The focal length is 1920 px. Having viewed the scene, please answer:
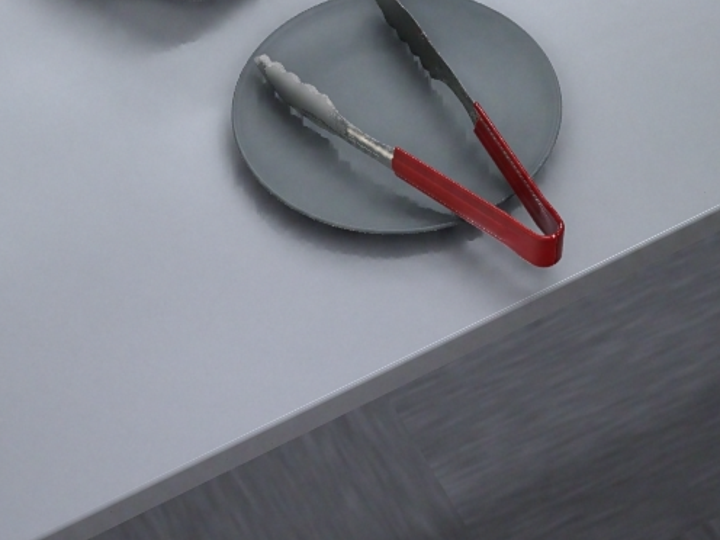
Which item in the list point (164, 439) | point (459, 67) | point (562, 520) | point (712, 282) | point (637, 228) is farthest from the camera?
point (712, 282)

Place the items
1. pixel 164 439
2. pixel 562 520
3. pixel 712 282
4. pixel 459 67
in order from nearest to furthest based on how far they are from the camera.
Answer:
pixel 164 439
pixel 459 67
pixel 562 520
pixel 712 282

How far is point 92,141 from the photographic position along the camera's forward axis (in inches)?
47.29

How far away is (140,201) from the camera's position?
1170mm

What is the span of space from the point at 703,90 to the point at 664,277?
85.5 cm

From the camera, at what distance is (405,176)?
1135mm

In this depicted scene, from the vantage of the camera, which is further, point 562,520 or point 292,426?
point 562,520

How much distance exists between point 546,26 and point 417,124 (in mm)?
122

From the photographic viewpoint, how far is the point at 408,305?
111.2 cm

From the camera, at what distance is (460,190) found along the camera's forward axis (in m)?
1.109

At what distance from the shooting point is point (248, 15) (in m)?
1.264

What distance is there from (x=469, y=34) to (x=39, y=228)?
0.989ft

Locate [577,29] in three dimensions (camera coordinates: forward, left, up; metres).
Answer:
(1.243, -0.141, 0.156)

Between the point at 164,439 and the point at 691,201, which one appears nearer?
the point at 164,439

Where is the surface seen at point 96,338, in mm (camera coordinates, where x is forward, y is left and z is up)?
(1107, 152, -40)

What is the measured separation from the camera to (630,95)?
120.6 centimetres

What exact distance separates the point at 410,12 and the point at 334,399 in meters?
0.294

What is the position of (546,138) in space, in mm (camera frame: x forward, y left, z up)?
(1165, -114, 80)

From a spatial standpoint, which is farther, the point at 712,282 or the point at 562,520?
the point at 712,282

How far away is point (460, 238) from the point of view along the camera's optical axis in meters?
1.141

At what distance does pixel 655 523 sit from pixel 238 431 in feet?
2.914

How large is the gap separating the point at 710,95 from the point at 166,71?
1.139ft

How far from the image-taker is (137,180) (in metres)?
1.180
